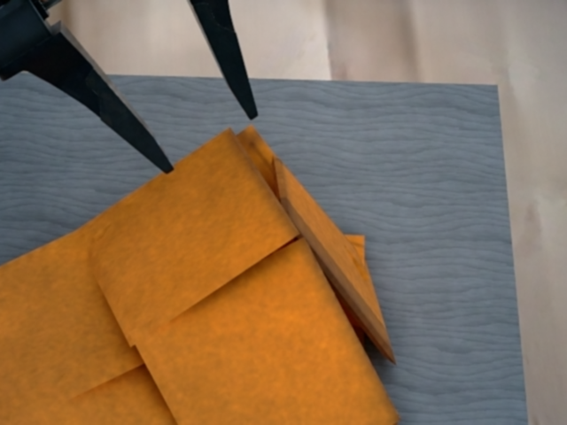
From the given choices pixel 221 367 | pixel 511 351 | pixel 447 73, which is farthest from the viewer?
pixel 447 73

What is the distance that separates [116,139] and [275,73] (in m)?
0.16

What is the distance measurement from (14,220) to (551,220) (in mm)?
268

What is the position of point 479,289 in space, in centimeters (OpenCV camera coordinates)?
(8.2, 3.2, 90.5)

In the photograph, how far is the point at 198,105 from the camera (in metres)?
0.97

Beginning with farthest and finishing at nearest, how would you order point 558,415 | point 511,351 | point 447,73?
point 447,73, point 558,415, point 511,351

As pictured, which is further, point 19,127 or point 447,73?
point 447,73

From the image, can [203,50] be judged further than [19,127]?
Yes

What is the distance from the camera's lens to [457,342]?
0.89 metres

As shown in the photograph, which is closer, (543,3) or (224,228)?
(224,228)

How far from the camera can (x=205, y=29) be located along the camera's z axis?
0.82 meters

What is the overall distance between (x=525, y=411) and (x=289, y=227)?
126 mm

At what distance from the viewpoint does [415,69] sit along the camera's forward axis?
1.11 m

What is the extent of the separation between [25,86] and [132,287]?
17.5 cm

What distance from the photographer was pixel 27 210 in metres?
0.93

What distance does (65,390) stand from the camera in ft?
2.69

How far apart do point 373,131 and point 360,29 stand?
0.17 meters

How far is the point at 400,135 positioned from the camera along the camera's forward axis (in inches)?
38.02

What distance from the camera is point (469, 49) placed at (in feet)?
3.67

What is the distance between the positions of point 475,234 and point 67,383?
202 millimetres

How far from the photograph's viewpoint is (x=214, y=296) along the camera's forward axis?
0.82 metres

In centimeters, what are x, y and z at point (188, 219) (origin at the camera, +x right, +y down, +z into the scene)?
(-3.7, 0.3, 85.0)

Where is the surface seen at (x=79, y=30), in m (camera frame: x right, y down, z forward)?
(-0.105, -0.094, 1.118)
